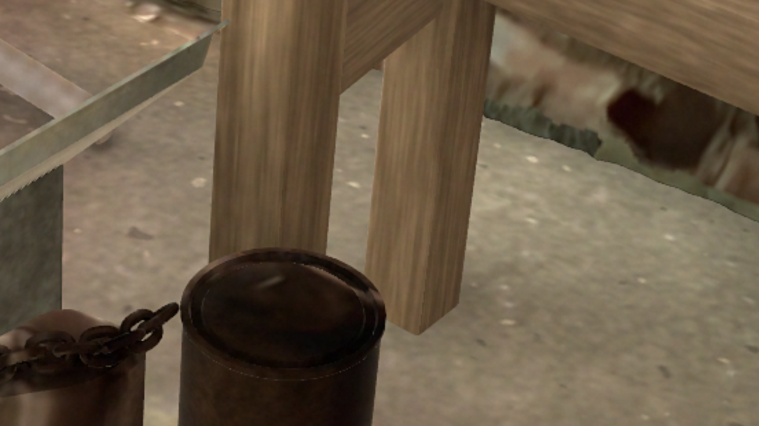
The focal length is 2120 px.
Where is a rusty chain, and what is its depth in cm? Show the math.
Location: (28, 353)
Edge pixels: (45, 331), (54, 372)
Size in pixels = sqrt((54 - 45)**2 + (372 - 331)**2) = 42 px
True size ~ 2.0 cm
Depth = focal length * true size / size in pixels = 2120 * 2.0 / 42 = 101.0 cm
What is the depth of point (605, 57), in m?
1.550
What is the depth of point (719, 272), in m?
1.441
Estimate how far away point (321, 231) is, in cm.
115.3
